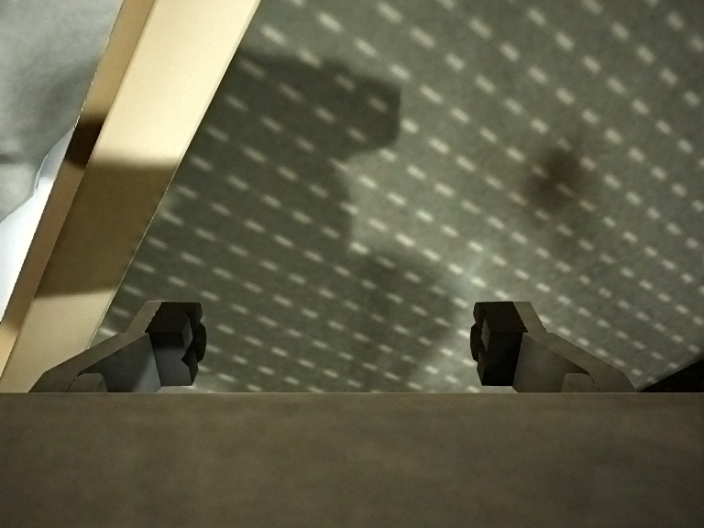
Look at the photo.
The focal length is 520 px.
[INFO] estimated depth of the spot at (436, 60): 13.5 in
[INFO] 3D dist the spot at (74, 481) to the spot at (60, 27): 8.3 in
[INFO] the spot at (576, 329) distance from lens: 19.0 in
